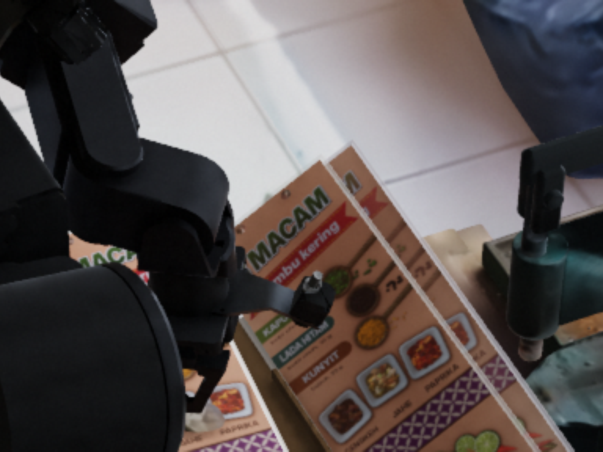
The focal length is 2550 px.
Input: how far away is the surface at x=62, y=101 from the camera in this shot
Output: About 1.81 meters
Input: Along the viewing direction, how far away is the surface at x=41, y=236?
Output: About 1.42 meters
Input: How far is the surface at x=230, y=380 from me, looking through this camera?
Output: About 1.98 meters
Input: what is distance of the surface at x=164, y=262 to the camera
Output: About 1.79 meters
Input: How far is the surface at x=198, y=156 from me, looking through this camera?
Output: About 1.80 meters
